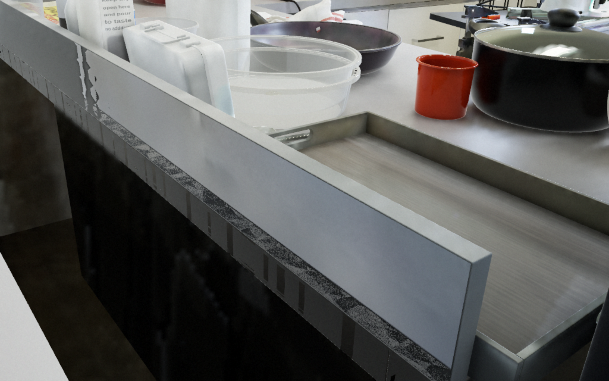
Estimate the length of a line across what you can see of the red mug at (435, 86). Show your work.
Real size ≈ 8.0 cm
Edge pixels: (416, 85), (470, 89)
Apparent size = √((470 - 416)² + (89 - 85)²) = 54 px
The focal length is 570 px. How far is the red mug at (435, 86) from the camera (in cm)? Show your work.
Distance = focal length · real size / apparent size = 570 · 8.0 / 54 = 84.4 cm
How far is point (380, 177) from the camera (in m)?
0.65
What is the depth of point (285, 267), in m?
0.49
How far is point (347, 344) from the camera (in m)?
0.46
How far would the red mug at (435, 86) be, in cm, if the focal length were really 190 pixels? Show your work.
Distance = focal length · real size / apparent size = 190 · 8.0 / 54 = 28.1 cm
